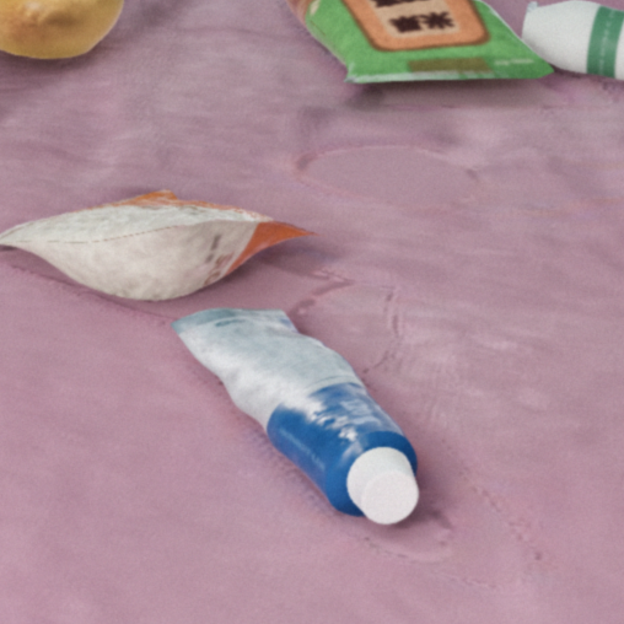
[request] What depth does the camera see the green snack bag located at (426, 11) at? I need it in m. A rough figure will do.
[reply] 1.7 m
[request] Give the range difference of the spot at (64, 16) relative to the spot at (241, 333). I need it in m. A rough figure will do.
[reply] 0.3 m
[request] Tell me how far into the scene the spot at (290, 235) sits, measured from the camera. I need it in m. A rough figure will do.
[reply] 1.4 m
[request] Range to the spot at (456, 62)? I need it in m. A rough figure will do.
[reply] 1.7 m
[request] what is distance of the spot at (372, 76) to the camera
I need it in m. A rough figure will do.
[reply] 1.6 m
[request] does the spot at (423, 49) sit closer to the lens than the spot at (356, 386) does
Answer yes or no.
[reply] no
